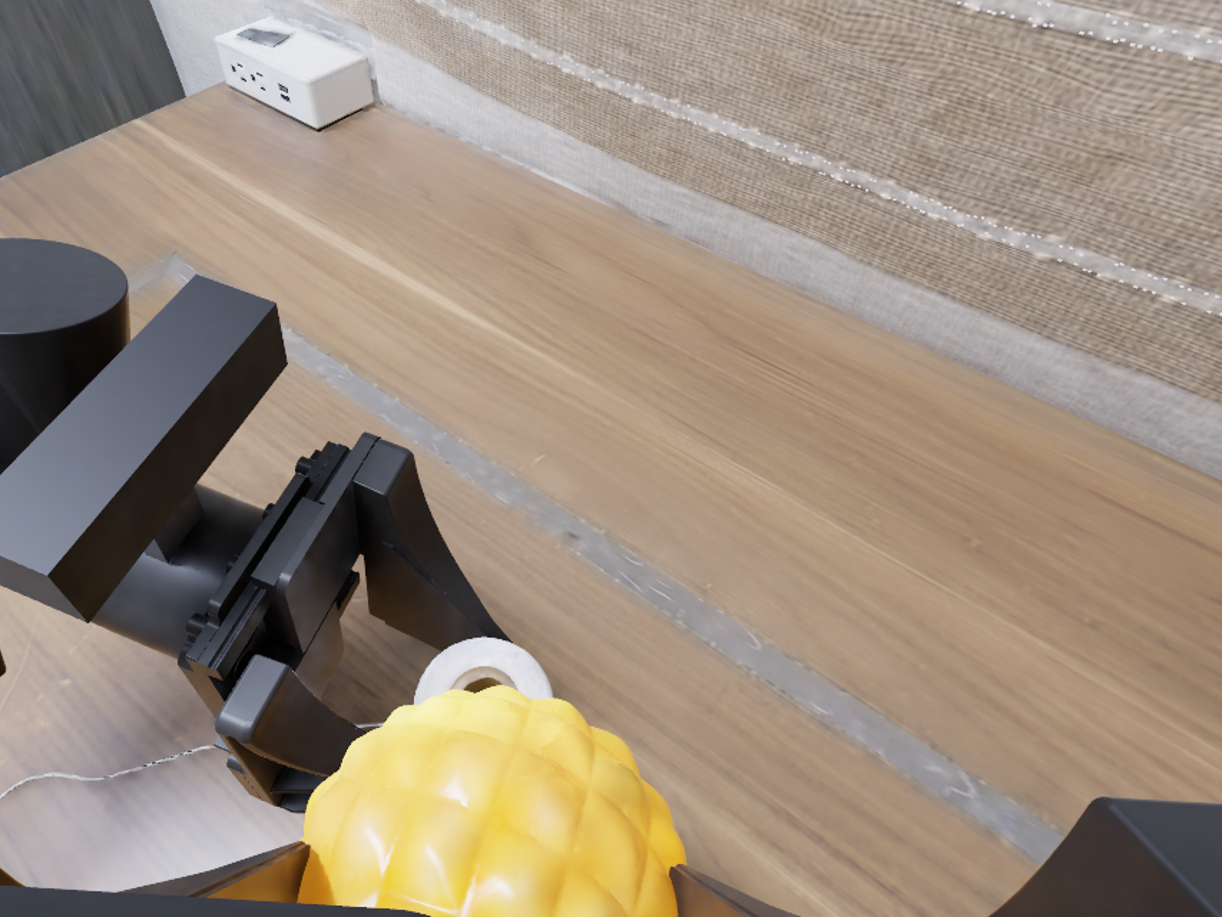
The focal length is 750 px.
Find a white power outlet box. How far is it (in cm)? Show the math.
Pixel: (270, 49)
Edges: (213, 39), (368, 104)
Span in the image = √((368 − 213)² + (104 − 39)²) = 168 px
Real span ≈ 15.7 cm
Depth = focal length × real span ÷ span in the image = 750 × 15.7 ÷ 168 = 70.1 cm
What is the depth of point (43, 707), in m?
0.356
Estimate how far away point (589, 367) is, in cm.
49.3
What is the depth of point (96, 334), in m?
0.209
